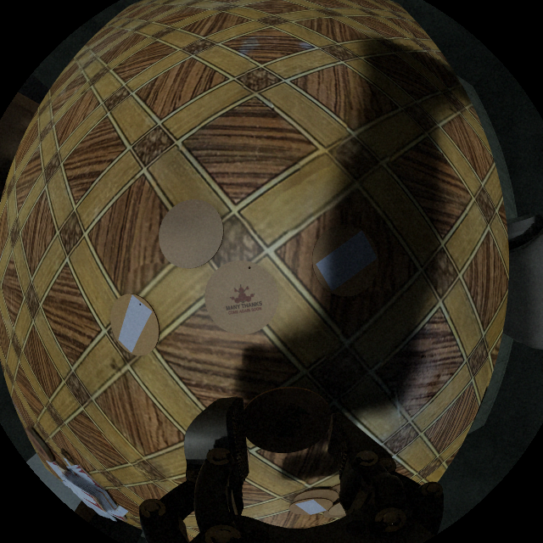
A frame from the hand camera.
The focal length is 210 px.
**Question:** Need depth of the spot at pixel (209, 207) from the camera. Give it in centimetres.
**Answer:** About 15.2 centimetres.

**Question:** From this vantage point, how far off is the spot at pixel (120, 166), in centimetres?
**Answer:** About 15.5 centimetres.

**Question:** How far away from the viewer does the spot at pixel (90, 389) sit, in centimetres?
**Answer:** About 15.0 centimetres.

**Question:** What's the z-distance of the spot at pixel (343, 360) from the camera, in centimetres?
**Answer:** About 15.3 centimetres.

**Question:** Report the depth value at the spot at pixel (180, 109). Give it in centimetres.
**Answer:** About 15.6 centimetres.

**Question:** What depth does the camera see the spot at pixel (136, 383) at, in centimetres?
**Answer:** About 15.1 centimetres.

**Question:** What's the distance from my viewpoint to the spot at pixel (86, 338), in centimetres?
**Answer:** About 15.1 centimetres.

